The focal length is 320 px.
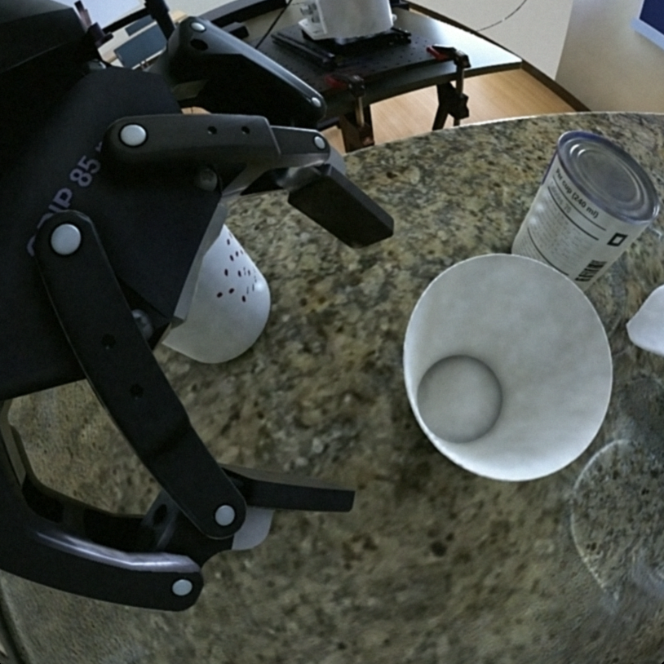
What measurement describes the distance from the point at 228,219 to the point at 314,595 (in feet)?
1.09

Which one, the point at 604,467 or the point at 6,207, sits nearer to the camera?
the point at 6,207

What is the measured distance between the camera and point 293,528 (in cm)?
19.6

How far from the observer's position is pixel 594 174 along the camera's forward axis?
0.13 metres

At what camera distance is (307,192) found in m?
0.10

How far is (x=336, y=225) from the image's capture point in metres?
0.12

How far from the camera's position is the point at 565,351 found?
0.410ft

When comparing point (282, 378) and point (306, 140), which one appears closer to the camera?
point (306, 140)

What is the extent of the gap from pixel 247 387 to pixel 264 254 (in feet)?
0.38

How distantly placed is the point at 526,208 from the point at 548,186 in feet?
0.36

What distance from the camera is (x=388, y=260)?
0.25 m

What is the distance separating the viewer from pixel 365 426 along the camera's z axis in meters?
0.21

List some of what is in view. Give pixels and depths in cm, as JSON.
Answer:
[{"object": "white cup", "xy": [520, 324], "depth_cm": 15.0}]

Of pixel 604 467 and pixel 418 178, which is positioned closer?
pixel 604 467

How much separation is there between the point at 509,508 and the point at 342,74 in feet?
1.86

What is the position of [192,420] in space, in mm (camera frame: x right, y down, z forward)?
(-111, 70, 235)

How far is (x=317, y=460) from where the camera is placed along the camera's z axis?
210 mm

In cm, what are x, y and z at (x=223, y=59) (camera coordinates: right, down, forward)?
(-3.1, -7.7, 6.5)
